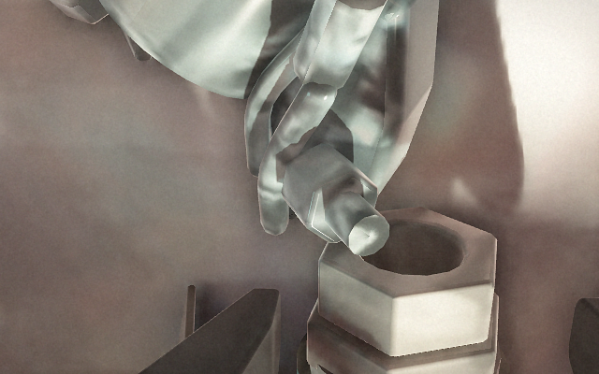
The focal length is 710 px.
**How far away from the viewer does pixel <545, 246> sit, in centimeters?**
11.7 cm

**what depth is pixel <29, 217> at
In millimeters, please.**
136 mm

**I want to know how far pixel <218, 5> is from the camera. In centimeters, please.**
8.3 cm

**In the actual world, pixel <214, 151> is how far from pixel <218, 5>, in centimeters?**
4.2 cm

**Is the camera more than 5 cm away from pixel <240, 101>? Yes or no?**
Yes

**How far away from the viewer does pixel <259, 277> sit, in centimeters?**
13.2 cm

